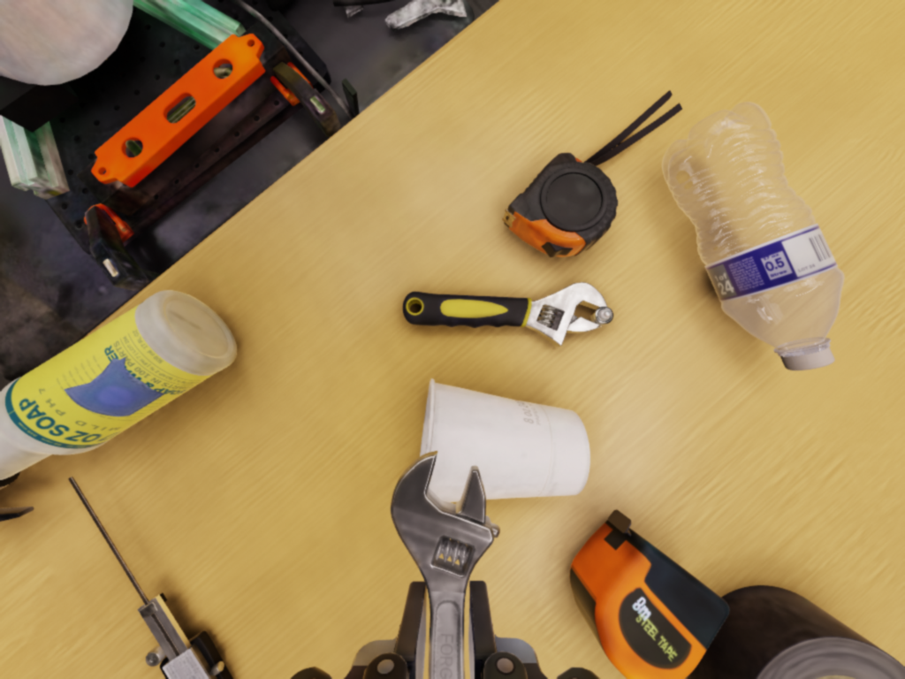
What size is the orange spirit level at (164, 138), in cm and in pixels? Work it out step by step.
Actual size ≈ 22.1 cm
Endpoints: (96, 198), (278, 40)
Apparent size = √((278 − 96)² + (198 − 40)²) = 241 px
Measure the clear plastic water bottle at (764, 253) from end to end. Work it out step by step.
Actual size ≈ 18.5 cm
Endpoints: (700, 120), (812, 353)
Apparent size = √((812 − 700)² + (353 − 120)²) = 259 px
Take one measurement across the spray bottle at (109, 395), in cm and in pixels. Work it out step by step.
Actual size ≈ 6.8 cm
Endpoints: (76, 342), (129, 427)
Apparent size = √((129 − 76)² + (427 − 342)²) = 100 px
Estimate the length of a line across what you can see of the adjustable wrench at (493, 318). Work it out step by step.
Actual size ≈ 16.0 cm
Endpoints: (410, 323), (612, 311)
Apparent size = √((612 − 410)² + (323 − 311)²) = 202 px
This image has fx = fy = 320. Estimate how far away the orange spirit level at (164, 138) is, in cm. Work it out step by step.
Depth = focal length × actual size ÷ apparent size = 320 × 22.1 ÷ 241 = 29.3 cm
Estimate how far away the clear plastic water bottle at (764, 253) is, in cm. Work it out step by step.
Depth = focal length × actual size ÷ apparent size = 320 × 18.5 ÷ 259 = 22.9 cm
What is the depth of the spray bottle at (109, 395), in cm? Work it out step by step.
Depth = focal length × actual size ÷ apparent size = 320 × 6.8 ÷ 100 = 21.8 cm
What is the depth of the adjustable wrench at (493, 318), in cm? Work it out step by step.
Depth = focal length × actual size ÷ apparent size = 320 × 16.0 ÷ 202 = 25.3 cm
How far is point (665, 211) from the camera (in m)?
0.282
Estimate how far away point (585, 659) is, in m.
0.255
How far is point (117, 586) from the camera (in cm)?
26.3
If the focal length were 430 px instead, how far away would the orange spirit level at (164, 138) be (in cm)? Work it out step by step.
Depth = focal length × actual size ÷ apparent size = 430 × 22.1 ÷ 241 = 39.4 cm
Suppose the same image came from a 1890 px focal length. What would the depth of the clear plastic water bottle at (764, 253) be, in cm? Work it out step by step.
Depth = focal length × actual size ÷ apparent size = 1890 × 18.5 ÷ 259 = 135.0 cm
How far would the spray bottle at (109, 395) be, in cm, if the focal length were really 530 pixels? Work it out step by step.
Depth = focal length × actual size ÷ apparent size = 530 × 6.8 ÷ 100 = 36.0 cm
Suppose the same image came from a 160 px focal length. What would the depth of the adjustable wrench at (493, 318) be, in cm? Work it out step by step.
Depth = focal length × actual size ÷ apparent size = 160 × 16.0 ÷ 202 = 12.7 cm
